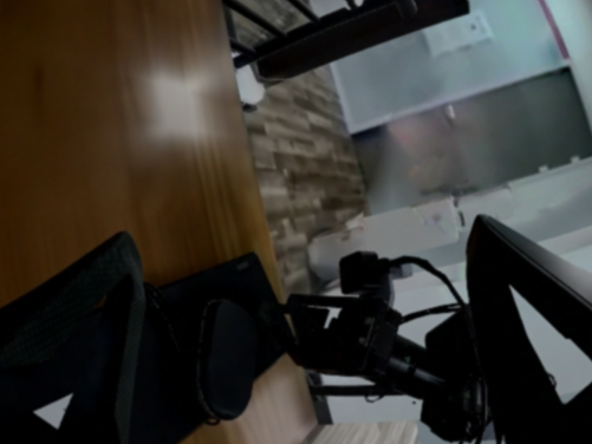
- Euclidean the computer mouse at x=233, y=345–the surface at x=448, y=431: 24.7 cm
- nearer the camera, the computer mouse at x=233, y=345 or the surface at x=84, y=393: The surface at x=84, y=393
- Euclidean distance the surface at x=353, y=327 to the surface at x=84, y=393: 26.5 cm
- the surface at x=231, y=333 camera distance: 31.5 cm
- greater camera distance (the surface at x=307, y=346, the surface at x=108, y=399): The surface at x=307, y=346
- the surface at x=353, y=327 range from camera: 32.0 cm
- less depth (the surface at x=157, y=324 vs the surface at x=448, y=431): The surface at x=157, y=324
